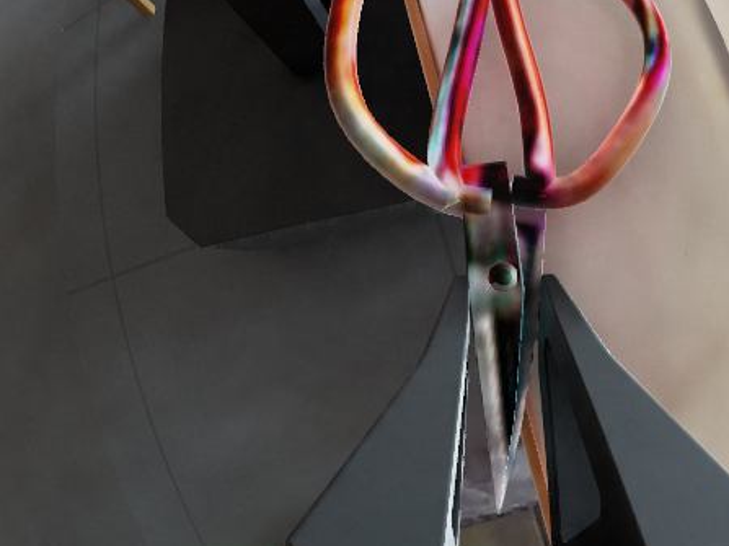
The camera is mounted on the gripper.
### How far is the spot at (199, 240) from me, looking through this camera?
71.5 cm

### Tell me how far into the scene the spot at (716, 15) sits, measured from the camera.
9.6 cm

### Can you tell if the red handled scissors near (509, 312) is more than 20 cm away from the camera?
no

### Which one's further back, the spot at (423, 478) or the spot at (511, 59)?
the spot at (511, 59)

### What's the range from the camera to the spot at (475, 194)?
10.5 cm

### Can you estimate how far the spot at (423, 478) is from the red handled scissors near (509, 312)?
5.8 cm

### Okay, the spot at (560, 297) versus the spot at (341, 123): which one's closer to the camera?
the spot at (560, 297)

